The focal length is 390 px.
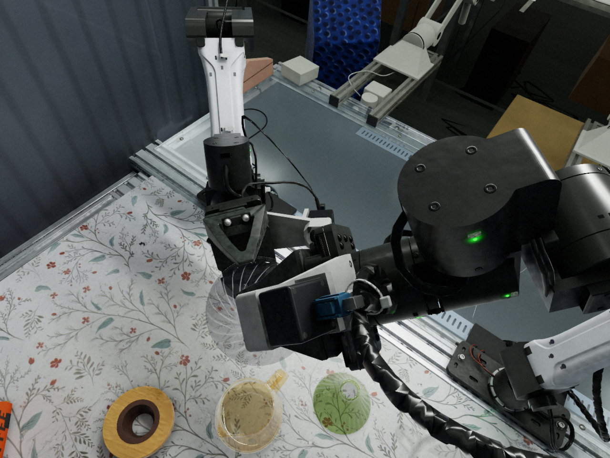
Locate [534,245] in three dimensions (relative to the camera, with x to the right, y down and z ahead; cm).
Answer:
(12.5, 0.9, 21.2)

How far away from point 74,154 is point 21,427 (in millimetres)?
504

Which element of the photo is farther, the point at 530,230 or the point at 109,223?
the point at 109,223

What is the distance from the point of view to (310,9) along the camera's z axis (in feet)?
6.365

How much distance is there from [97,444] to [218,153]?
47.4 centimetres

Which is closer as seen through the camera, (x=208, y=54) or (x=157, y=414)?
(x=208, y=54)

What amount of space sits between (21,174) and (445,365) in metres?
0.860

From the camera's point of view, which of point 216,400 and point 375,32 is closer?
point 216,400

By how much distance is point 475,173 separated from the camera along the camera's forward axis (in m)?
0.193

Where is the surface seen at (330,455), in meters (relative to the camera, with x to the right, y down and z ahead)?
(0.040, 0.348, 0.599)

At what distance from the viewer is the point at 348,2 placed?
179.2cm

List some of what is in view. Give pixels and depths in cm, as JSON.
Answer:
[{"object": "yellow glass coffee pot", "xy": [256, 416], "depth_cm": 61.8}, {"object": "white box", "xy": [292, 67], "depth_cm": 113.9}, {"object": "green dripper", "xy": [351, 416], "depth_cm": 59.9}, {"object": "wooden ring", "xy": [119, 444], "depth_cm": 56.1}]

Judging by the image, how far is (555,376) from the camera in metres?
0.509

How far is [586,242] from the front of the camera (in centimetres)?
22.4

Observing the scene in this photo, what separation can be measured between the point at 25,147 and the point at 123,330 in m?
0.379

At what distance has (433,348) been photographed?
0.724 meters

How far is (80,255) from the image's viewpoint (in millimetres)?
765

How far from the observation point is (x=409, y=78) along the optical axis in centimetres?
117.0
